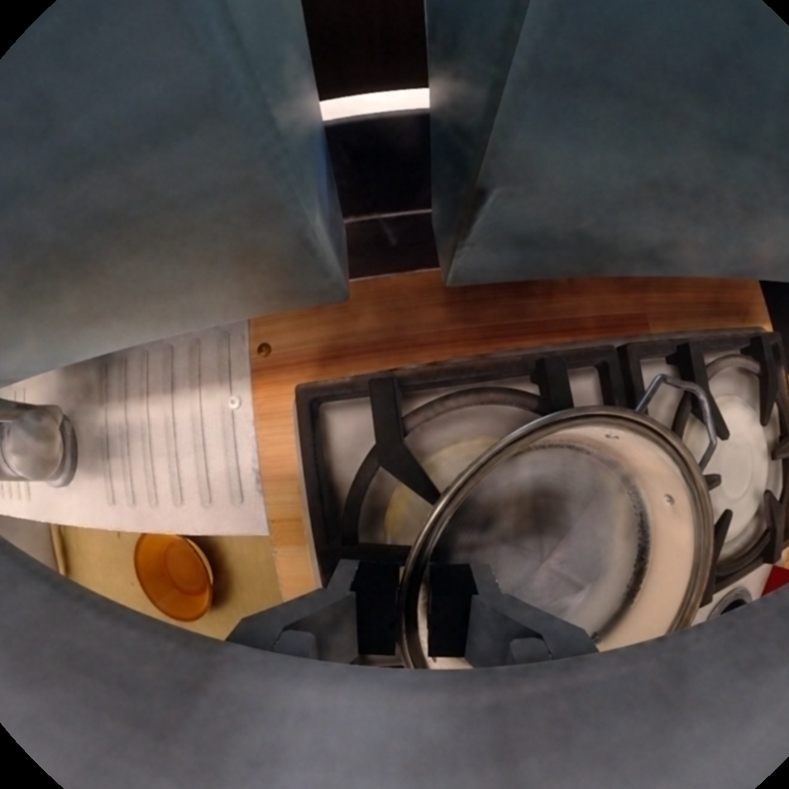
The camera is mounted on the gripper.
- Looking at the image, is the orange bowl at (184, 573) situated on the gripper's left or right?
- left
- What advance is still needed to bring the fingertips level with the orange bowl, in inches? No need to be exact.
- 6 inches
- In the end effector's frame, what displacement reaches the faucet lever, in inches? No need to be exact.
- left by 7 inches, up by 1 inch, forward by 0 inches
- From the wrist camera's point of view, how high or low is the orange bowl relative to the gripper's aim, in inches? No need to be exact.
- down by 4 inches
